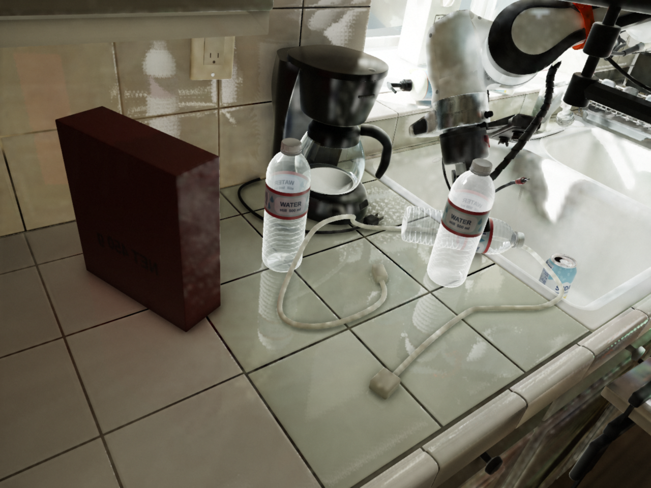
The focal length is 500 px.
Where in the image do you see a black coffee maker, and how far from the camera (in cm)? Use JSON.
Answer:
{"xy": [342, 90], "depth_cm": 74.0}

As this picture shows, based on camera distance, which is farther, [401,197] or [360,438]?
[401,197]

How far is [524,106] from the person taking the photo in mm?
1360

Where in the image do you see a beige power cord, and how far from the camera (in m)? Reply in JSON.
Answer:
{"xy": [381, 386], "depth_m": 0.576}

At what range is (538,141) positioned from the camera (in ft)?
4.242

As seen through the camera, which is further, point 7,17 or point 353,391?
point 353,391

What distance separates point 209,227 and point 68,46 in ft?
1.053

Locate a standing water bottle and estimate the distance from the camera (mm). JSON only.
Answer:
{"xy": [456, 248], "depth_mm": 715}

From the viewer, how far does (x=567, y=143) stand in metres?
1.386

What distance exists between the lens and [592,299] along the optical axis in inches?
46.13

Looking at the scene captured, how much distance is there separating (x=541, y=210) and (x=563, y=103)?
274mm

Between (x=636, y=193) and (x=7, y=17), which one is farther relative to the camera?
(x=636, y=193)

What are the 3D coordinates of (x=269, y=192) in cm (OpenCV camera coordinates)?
(-7.5, -6.8, 67.1)

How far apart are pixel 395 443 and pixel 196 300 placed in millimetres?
287

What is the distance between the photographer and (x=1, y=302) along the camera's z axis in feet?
2.079

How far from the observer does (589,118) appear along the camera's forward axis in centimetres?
141.8

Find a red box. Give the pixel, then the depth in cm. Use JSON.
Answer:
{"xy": [128, 172], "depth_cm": 53.8}

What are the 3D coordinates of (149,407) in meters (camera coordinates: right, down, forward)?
(-0.189, 0.175, 0.537)

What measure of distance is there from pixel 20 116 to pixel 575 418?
107.2 cm

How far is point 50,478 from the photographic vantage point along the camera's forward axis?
465mm

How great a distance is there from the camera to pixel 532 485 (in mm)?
1134
